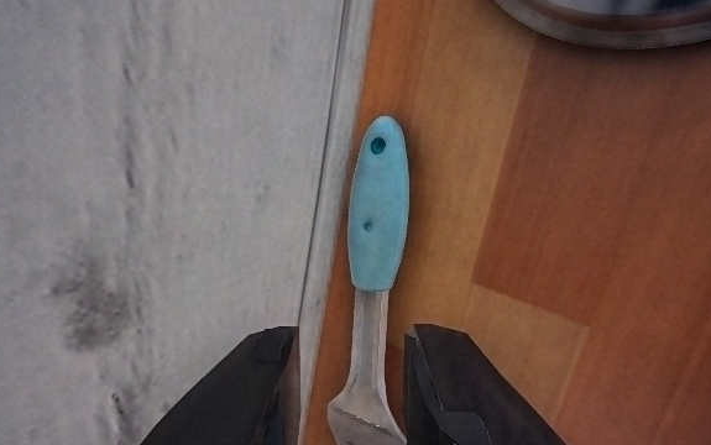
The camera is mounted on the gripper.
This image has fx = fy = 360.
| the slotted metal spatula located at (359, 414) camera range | 10.6 centimeters |
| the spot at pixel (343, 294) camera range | 12.7 centimeters |
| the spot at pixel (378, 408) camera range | 10.2 centimeters |
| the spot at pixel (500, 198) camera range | 9.2 centimeters |
